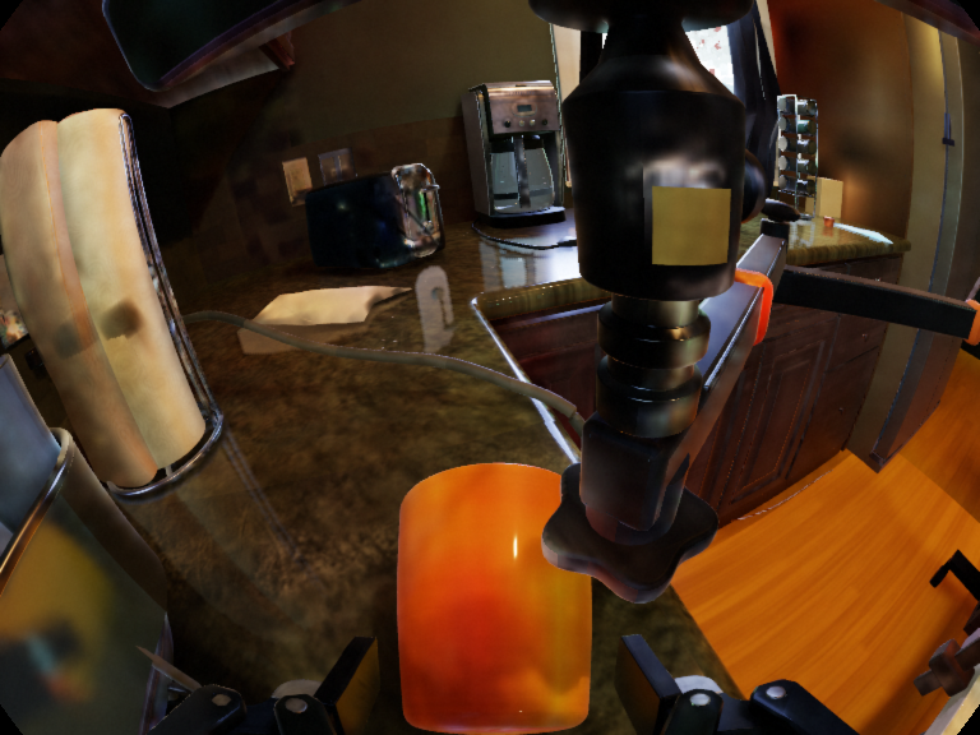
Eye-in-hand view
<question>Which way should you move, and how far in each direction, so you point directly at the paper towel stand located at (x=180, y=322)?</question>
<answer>Translate 0.256 m to the left and 0.153 m up.</answer>
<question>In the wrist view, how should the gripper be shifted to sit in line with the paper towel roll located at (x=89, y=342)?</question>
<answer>Just 0.288 m to the left and 0.124 m up.</answer>
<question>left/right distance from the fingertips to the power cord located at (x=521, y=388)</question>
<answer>0.020 m to the right, approximately.</answer>
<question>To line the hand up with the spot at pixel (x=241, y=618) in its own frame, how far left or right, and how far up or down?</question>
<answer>The in-plane displacement from the gripper axis to the spot at pixel (x=241, y=618) amounts to 0.128 m to the left and 0.024 m down.</answer>
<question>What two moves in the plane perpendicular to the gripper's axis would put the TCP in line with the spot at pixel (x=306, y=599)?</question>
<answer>In the gripper's frame, pointing the fingers straight at the spot at pixel (x=306, y=599) calls for a shift of 0.093 m to the left and 0.011 m down.</answer>
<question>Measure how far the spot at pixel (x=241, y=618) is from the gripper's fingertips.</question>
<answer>I estimate 0.136 m.</answer>
